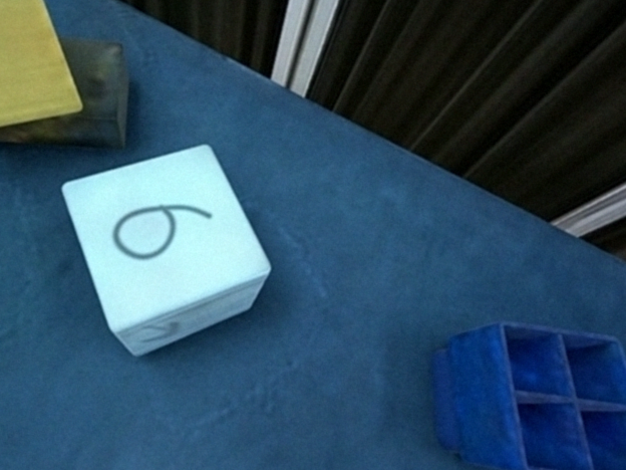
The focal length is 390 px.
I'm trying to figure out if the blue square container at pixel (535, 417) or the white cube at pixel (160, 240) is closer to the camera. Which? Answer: That's the white cube.
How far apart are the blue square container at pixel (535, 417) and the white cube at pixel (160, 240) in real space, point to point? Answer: Close to 19.6 centimeters.
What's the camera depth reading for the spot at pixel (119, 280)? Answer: Maybe 14.2 centimeters.
